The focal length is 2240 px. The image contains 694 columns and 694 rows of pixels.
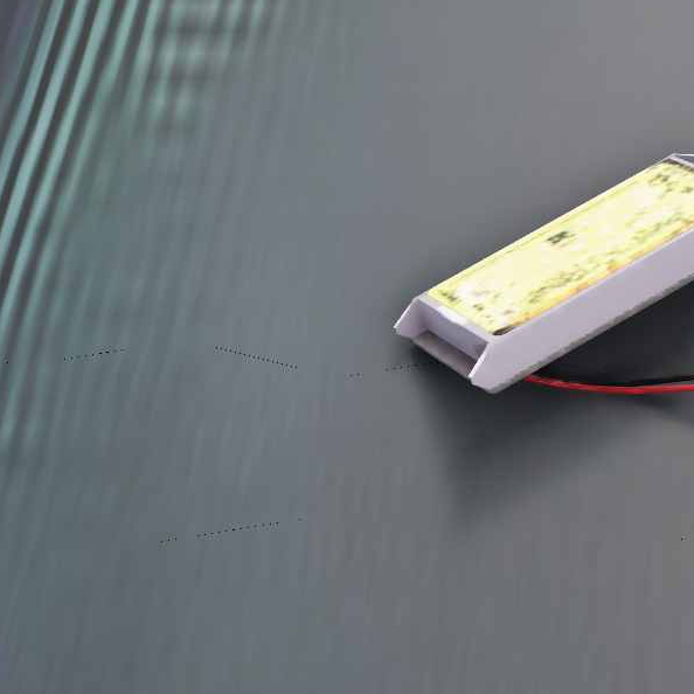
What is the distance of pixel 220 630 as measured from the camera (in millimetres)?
653

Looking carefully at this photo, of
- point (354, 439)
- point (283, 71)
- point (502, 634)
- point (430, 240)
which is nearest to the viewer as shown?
point (502, 634)

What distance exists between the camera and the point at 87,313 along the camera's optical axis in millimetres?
732

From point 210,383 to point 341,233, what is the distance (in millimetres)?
71

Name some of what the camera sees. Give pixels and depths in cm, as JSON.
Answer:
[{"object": "yellow battery pack", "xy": [658, 257], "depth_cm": 66.4}]

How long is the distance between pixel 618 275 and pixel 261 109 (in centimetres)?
17.2

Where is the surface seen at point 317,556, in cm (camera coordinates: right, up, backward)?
(-0.9, -6.2, -66.4)

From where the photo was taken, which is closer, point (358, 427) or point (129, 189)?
point (358, 427)

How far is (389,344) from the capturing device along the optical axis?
70.8 centimetres

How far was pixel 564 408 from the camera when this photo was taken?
0.684 meters

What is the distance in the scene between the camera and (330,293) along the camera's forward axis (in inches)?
28.49

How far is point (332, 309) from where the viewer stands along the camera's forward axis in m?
0.720

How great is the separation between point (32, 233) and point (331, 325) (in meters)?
0.114

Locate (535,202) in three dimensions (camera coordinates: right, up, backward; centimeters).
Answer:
(6.2, 4.7, -73.5)

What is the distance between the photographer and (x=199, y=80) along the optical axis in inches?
31.12

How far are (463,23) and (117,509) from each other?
0.737 feet

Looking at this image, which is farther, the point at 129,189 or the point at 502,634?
the point at 129,189

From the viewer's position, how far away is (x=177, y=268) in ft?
2.424
